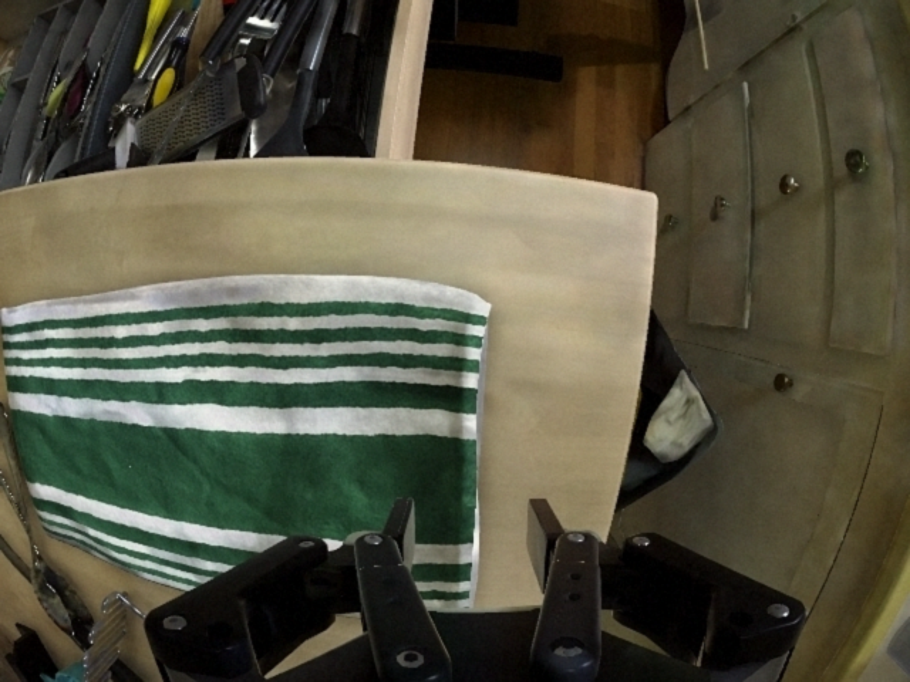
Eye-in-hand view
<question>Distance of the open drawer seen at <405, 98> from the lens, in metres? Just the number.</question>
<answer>0.297</answer>
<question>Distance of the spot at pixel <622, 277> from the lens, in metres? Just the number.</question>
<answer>0.182</answer>
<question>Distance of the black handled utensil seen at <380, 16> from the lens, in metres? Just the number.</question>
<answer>0.322</answer>
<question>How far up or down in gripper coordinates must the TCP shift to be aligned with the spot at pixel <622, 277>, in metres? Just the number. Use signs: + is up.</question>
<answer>0.098</answer>
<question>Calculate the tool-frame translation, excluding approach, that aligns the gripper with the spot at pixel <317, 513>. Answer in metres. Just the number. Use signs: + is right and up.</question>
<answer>-0.071, -0.012</answer>
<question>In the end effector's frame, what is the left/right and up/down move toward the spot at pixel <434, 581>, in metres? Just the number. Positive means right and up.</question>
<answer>-0.016, -0.049</answer>
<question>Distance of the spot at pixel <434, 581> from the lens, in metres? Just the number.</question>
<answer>0.191</answer>
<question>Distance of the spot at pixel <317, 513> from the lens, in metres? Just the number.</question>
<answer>0.188</answer>
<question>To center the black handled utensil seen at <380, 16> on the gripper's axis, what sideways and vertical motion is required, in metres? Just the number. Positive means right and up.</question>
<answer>-0.076, 0.374</answer>
